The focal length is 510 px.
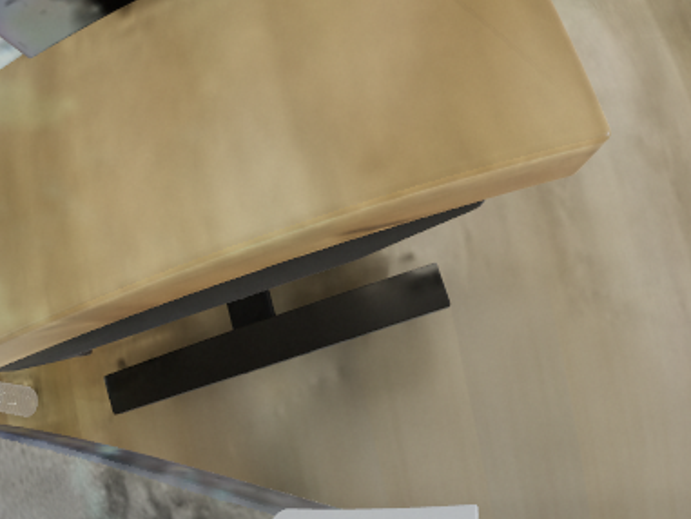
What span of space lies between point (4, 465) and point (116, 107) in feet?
0.483

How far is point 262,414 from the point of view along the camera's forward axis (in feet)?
2.845

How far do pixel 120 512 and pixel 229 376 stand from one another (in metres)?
0.676

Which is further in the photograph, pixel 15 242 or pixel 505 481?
pixel 505 481

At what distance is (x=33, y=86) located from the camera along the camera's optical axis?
0.104 m

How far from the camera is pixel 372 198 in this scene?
0.087 m

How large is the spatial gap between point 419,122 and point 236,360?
0.765 meters

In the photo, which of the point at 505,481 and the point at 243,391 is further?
the point at 243,391

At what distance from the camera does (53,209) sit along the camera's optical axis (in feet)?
0.322

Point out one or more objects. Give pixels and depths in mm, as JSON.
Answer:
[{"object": "water bottle", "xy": [13, 403], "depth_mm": 889}]

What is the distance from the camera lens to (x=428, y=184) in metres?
0.086

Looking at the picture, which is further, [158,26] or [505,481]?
[505,481]

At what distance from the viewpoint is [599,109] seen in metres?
0.083

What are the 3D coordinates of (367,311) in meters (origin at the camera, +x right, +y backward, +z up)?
(0.033, -0.784, -0.079)

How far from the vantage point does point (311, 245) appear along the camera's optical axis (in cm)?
10.6

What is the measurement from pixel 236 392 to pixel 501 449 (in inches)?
18.63

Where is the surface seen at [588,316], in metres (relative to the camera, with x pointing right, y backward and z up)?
(0.416, -0.806, -0.095)

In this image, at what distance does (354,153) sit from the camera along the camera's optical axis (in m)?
0.089
